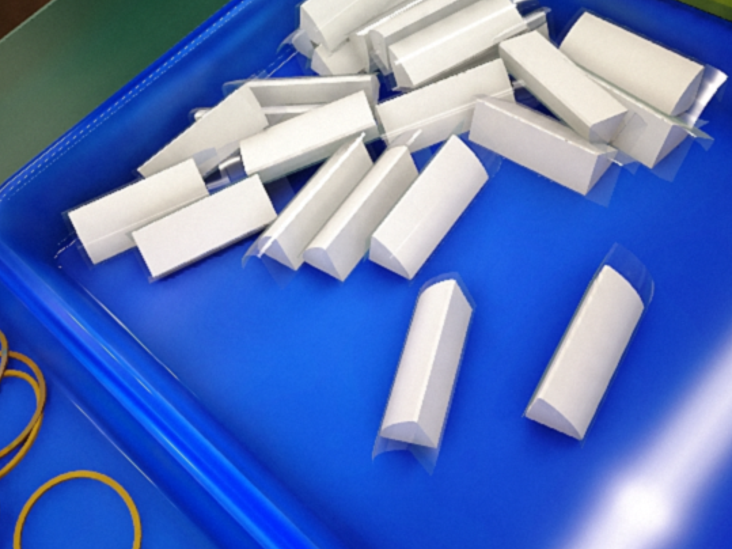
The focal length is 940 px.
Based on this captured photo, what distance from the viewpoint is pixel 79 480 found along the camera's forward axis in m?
0.319

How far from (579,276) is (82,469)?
186 millimetres

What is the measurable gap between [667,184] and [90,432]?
227 millimetres

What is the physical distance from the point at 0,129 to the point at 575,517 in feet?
0.998

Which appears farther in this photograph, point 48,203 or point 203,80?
point 203,80

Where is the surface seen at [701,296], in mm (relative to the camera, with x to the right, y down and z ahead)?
(113, 8, 321)

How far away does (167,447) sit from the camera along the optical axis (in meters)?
0.290

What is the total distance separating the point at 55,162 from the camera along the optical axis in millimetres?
366

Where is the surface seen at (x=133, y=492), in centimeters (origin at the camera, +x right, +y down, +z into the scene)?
(-7.8, 7.4, 31.3)

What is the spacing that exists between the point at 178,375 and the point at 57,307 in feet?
0.160

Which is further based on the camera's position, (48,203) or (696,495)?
(48,203)

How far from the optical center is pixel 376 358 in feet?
1.074

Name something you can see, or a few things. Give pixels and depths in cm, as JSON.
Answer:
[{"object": "white elongated block", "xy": [310, 147], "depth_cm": 35.7}]

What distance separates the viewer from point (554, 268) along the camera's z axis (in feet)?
1.103

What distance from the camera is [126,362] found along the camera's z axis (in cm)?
31.5

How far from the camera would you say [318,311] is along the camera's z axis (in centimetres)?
34.1

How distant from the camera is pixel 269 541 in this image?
266 mm

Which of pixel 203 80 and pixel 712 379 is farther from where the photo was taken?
pixel 203 80
